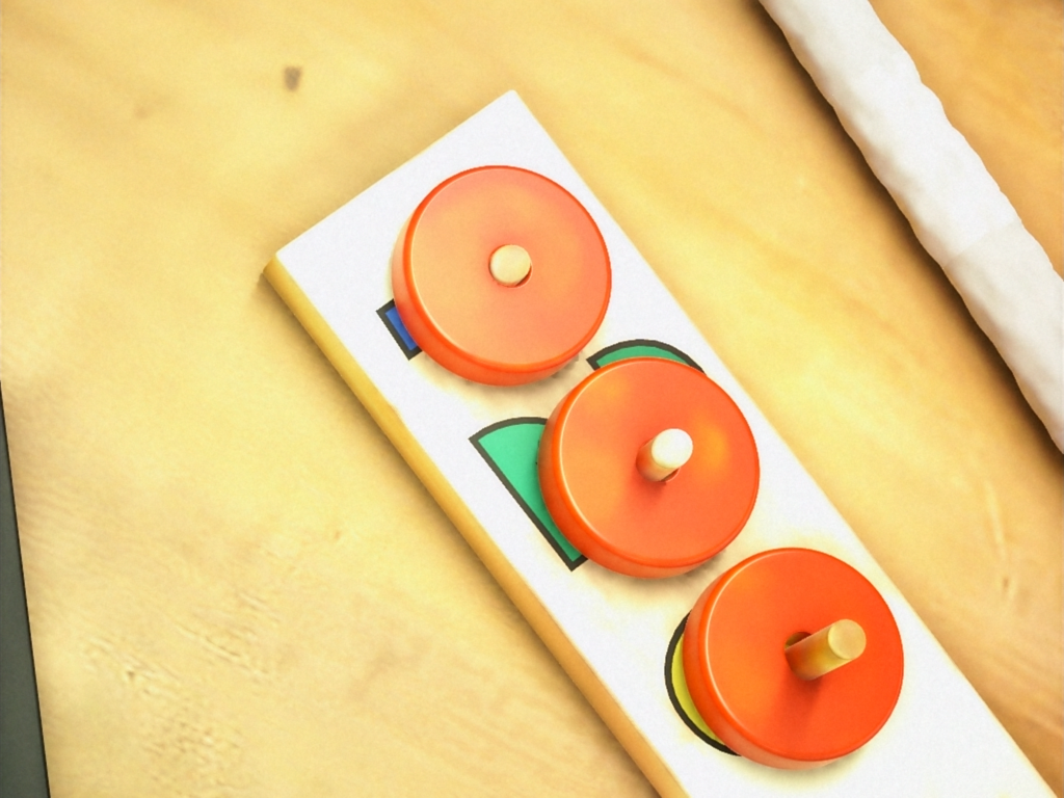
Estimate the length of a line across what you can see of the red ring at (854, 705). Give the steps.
Real span ≈ 3.6 cm
Opposite edges: (741, 561), (844, 756)
Apparent span = √((844 - 741)² + (756 - 561)²) = 221 px
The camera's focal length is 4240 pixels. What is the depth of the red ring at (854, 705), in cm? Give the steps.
Distance = focal length · real span / apparent span = 4240 · 3.6 / 221 = 69.1 cm
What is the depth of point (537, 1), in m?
0.747
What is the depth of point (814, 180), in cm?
75.4
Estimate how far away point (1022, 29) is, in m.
0.776
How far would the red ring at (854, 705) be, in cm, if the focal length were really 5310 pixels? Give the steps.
Distance = focal length · real span / apparent span = 5310 · 3.6 / 221 = 86.5 cm
